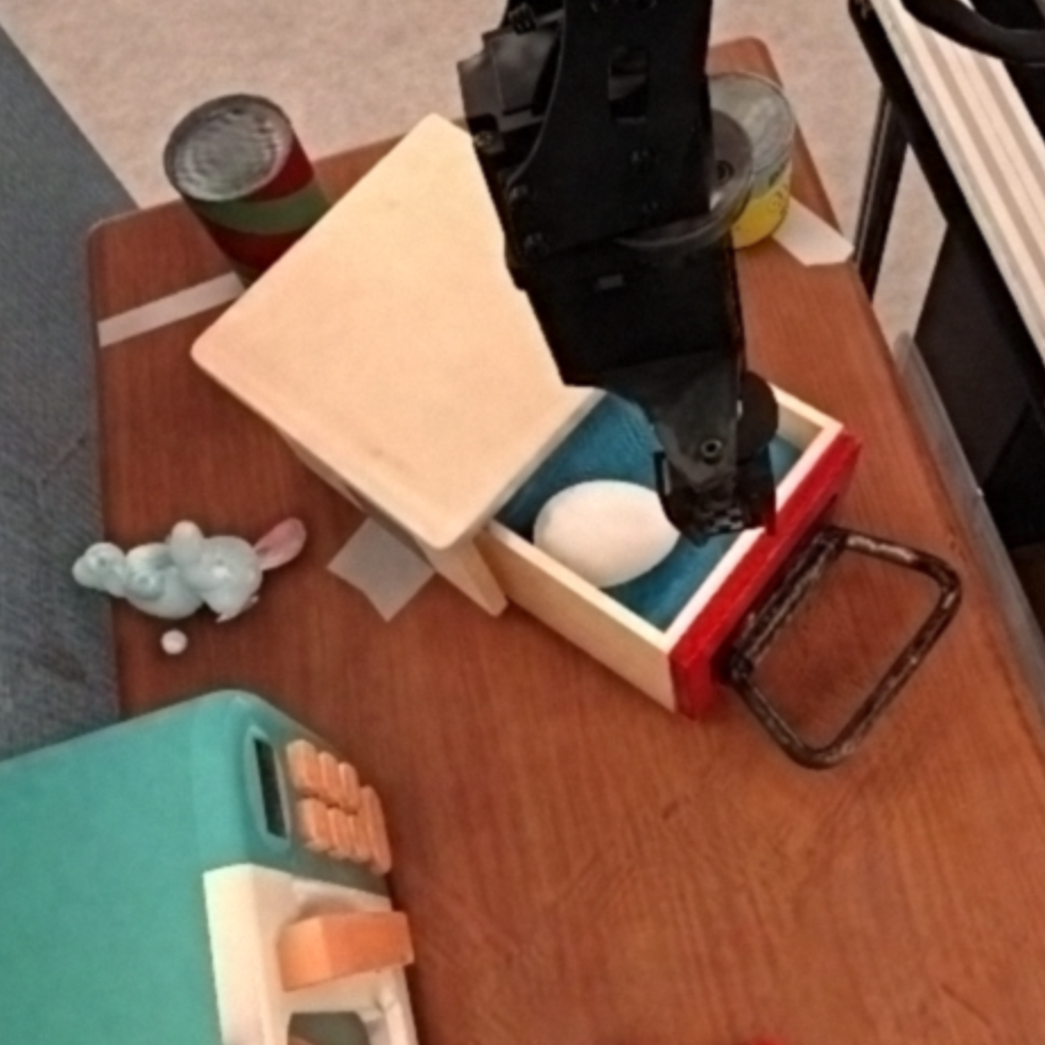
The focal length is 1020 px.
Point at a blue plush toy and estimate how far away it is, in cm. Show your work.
Location: (184, 553)
Opposite edges: (74, 577), (268, 569)
Size in pixels = sqrt((268 - 74)^2 + (577 - 569)^2) = 194 px
Real size: about 8.4 cm
Distance = focal length * real size / size in pixels = 1020 * 8.4 / 194 = 44.2 cm
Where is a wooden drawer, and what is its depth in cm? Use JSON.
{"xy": [611, 634], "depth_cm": 39.4}
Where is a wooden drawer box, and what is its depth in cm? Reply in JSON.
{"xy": [374, 378], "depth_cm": 39.8}
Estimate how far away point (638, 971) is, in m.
0.410
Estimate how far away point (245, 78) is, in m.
1.516
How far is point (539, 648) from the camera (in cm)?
46.0
